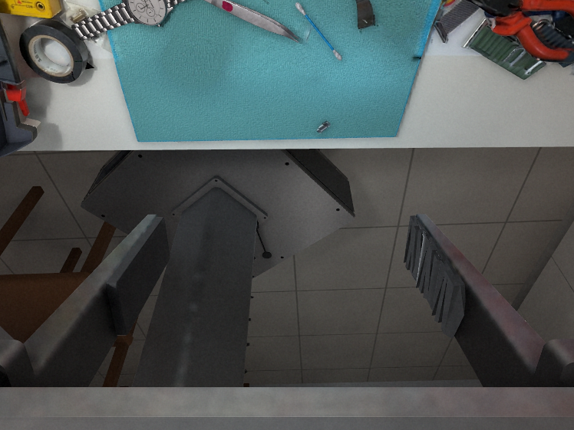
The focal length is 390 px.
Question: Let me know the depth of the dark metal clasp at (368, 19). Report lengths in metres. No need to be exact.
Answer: 0.40

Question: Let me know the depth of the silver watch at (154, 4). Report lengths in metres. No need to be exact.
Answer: 0.39

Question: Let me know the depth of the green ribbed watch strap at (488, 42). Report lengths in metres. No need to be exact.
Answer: 0.42

